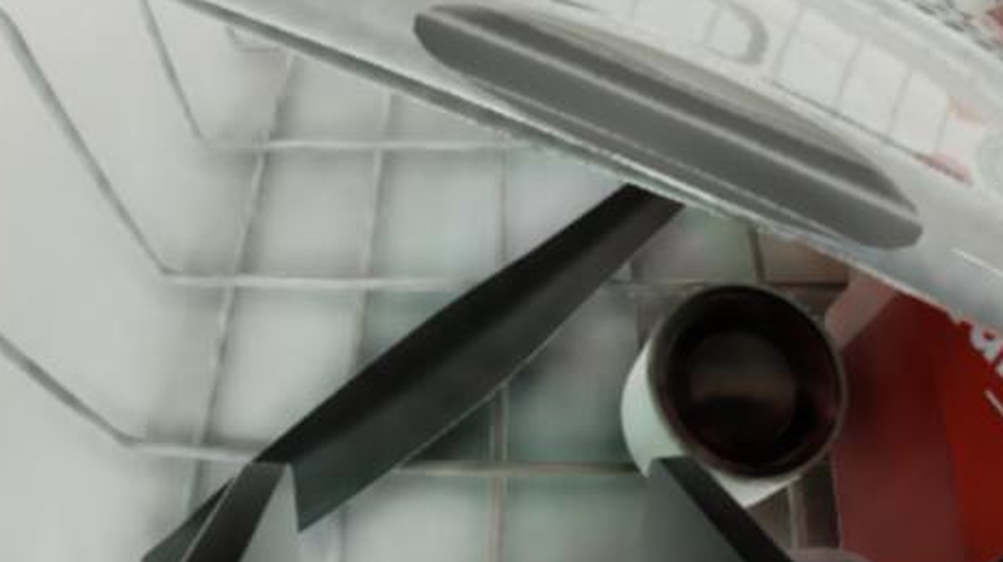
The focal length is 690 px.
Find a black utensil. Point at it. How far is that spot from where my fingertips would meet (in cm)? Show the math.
Where the fingertips would meet: pixel (469, 514), depth ≈ 9.8 cm
Black utensil: pixel (391, 400), depth ≈ 14.1 cm
Ahead = object depth − fingertip depth = 14.1 − 9.8 = 4.3 cm
Right of the fingertips ≈ -1.4 cm
Down from the fingertips ≈ -0.9 cm
Total distance = √(ahead² + right² + down²) = √(4.3² + (-1.4)² + (-0.9)²) = 4.6 cm
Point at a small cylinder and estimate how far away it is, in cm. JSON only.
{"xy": [719, 348], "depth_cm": 12.9}
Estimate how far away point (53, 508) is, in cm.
14.5
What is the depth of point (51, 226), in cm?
19.0
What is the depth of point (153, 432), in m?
0.15
